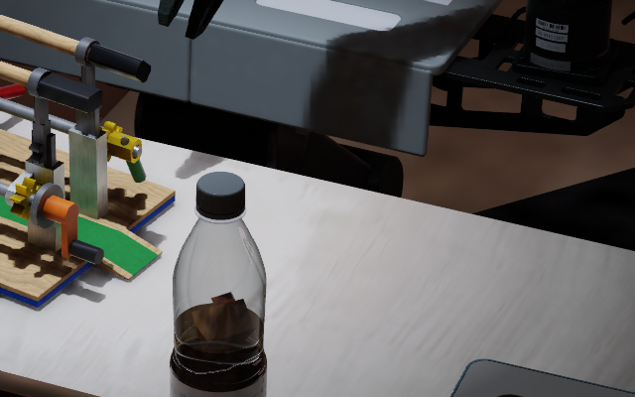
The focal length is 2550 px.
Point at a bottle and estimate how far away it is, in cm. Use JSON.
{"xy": [219, 293], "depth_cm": 161.3}
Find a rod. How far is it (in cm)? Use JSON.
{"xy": [97, 58], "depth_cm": 189.6}
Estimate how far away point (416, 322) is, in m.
1.889
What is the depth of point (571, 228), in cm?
313.9
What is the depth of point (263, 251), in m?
1.964
